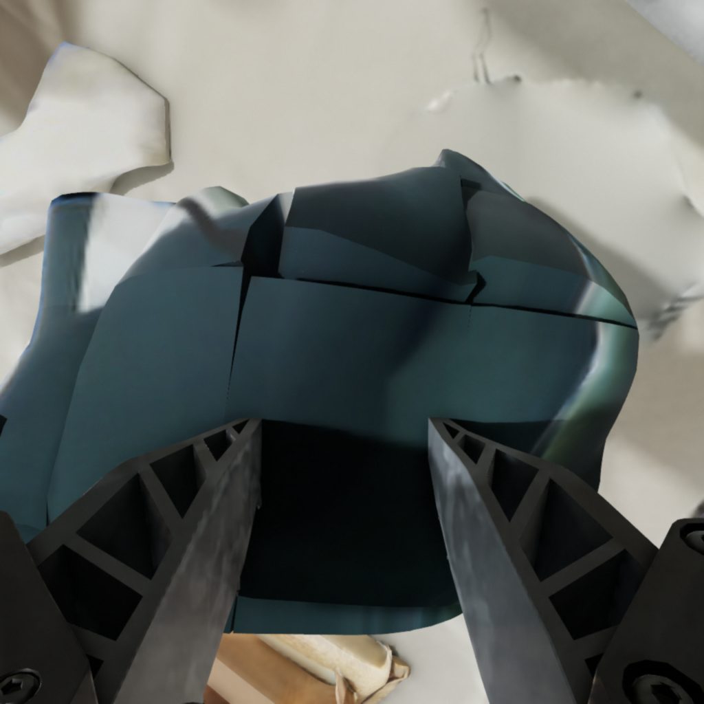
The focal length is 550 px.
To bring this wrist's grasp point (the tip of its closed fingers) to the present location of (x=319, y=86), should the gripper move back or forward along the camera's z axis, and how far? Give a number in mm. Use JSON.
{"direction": "forward", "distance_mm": 231}

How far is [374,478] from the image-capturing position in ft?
0.367

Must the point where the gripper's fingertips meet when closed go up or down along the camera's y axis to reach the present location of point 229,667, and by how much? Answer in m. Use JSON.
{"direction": "down", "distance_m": 0.255}

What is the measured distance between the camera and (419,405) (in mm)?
112

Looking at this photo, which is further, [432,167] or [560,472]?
[432,167]

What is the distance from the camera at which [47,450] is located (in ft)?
0.412

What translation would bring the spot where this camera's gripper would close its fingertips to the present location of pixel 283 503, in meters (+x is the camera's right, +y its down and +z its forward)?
(-0.012, 0.010, -0.014)

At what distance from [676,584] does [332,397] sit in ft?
0.226

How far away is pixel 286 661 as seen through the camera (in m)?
0.522

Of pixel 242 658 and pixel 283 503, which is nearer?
pixel 283 503

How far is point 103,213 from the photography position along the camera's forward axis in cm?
17.5

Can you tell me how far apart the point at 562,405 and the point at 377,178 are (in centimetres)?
7.4

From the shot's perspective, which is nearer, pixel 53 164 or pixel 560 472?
pixel 560 472

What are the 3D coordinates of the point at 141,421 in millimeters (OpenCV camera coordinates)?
(-44, 14, 116)

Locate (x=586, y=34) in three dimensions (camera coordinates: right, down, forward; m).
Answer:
(0.127, -0.172, 0.300)

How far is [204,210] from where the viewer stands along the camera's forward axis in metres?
0.139

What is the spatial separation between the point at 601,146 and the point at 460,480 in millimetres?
298

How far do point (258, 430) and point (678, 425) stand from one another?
0.354 m

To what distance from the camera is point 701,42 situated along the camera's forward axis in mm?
159

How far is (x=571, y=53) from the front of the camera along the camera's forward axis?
30.6cm

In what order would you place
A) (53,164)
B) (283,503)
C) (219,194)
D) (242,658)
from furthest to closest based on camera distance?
(242,658), (53,164), (219,194), (283,503)

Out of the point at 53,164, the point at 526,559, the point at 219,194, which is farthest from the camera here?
the point at 53,164

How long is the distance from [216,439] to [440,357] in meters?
0.047

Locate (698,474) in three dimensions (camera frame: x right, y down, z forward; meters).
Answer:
(0.236, 0.083, 0.377)

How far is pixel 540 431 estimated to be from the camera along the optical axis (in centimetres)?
11.9

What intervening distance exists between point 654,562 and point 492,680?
2.9 centimetres

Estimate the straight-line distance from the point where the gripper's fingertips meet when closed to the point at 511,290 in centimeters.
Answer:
5.1
